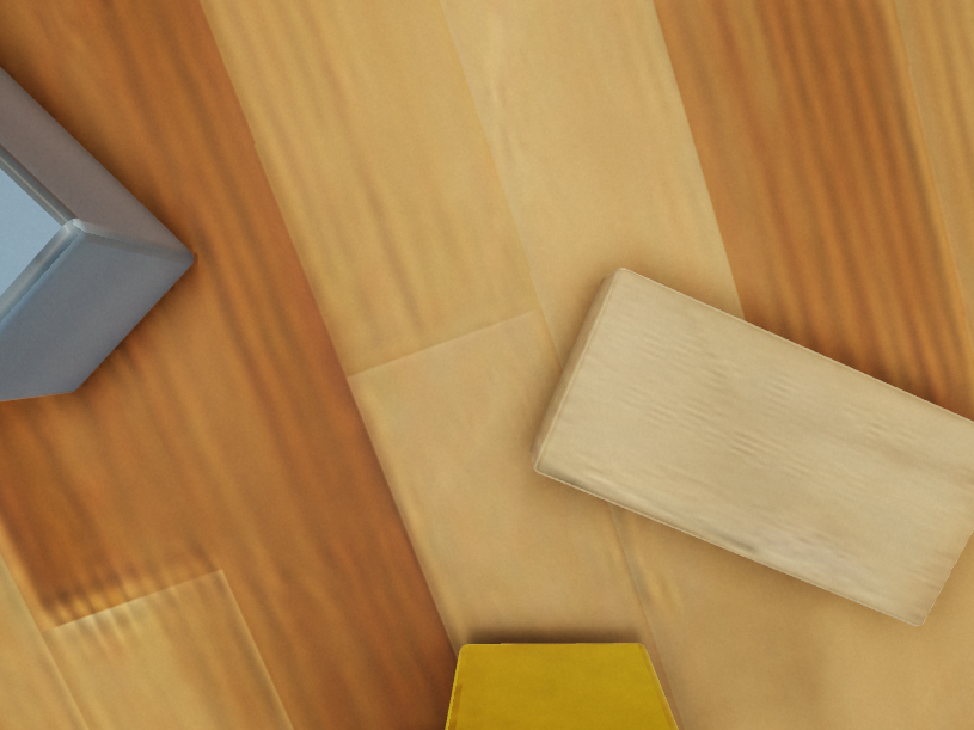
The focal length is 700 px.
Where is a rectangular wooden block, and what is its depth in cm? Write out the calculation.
Location: (855, 465)
Edge pixels: (566, 364), (967, 539)
Size in pixels = √((967 - 566)² + (539 - 364)²) = 438 px
True size ≈ 6.0 cm
Distance from the camera = focal length · true size / size in pixels = 700 · 6.0 / 438 = 9.6 cm
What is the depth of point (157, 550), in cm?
11.0
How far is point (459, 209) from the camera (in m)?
0.102
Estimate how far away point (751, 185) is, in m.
0.102
